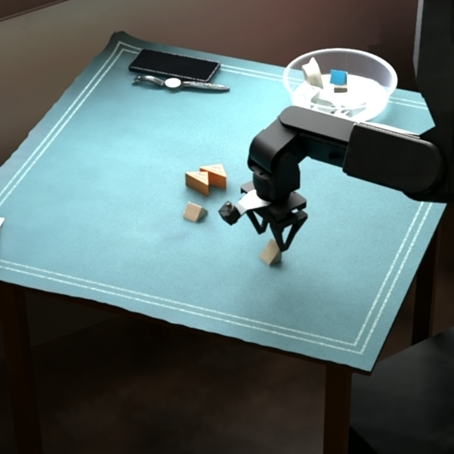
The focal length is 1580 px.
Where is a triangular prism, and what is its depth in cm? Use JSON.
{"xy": [195, 214], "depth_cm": 278.3}
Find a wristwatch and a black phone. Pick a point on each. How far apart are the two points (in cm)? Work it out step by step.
Wristwatch: at (168, 84), depth ≈ 312.5 cm
Black phone: at (198, 70), depth ≈ 316.1 cm
Gap across the image ≈ 6.7 cm
Depth gap = 316.1 - 312.5 = 3.6 cm
Total distance = sqrt(gap across the image^2 + depth gap^2) = sqrt(6.7^2 + 3.6^2) = 7.6 cm
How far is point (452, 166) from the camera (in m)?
2.368
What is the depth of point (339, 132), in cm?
248.4
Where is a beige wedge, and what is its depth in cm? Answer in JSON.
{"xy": [273, 250], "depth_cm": 268.5}
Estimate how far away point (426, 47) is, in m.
2.392
